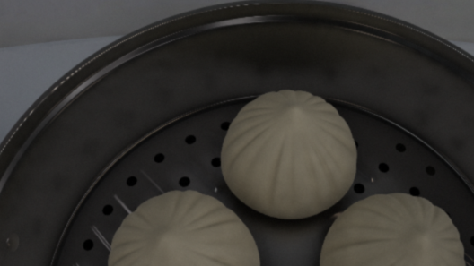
How wide is the white steamed baozi @ <260, 166> where the fingers would close on it?
=> ~7.4 cm
What depth would a depth sensor at the camera report for the white steamed baozi @ <260, 166>?
=> ~20.1 cm
